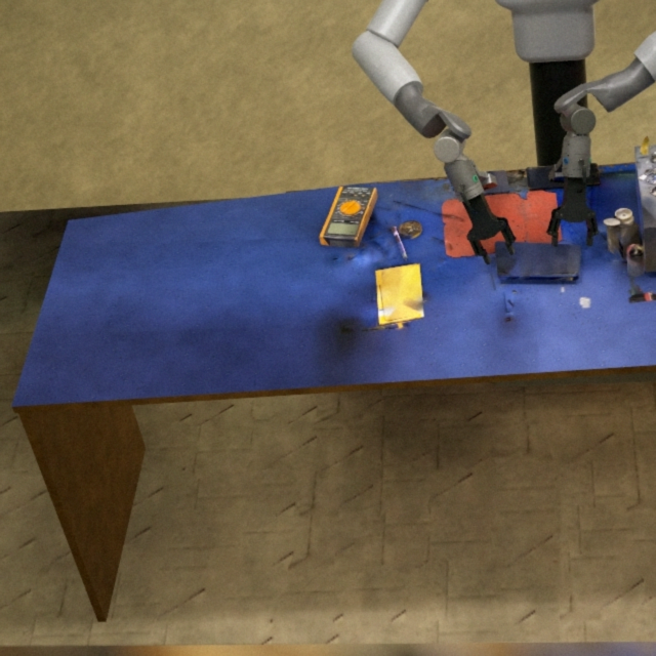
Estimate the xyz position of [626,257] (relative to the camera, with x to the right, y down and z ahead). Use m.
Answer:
(0.635, -0.149, 3.837)

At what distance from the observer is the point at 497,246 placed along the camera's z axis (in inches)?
153.11

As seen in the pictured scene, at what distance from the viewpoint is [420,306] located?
150.31 inches

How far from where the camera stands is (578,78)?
4.141 meters

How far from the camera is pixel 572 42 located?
4.030 metres

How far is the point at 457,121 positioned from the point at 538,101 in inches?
20.73

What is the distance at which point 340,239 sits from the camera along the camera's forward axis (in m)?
3.982

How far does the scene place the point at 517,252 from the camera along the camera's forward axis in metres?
3.865

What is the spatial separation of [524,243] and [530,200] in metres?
0.171

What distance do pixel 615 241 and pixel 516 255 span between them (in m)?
0.212

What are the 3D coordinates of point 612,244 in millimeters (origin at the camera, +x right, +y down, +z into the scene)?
(605, -178, 3838)

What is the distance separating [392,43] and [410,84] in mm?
134

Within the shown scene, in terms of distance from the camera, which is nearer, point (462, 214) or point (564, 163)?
point (564, 163)

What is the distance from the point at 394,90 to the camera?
3.831 m

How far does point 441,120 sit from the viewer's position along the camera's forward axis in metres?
3.772

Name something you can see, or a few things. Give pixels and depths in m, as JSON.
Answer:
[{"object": "yellow packet", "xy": [403, 280], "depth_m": 3.887}, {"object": "phone", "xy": [533, 256], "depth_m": 3.848}]

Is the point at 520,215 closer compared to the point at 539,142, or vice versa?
the point at 520,215

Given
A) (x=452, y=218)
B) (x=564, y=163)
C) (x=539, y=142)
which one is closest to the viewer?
(x=564, y=163)
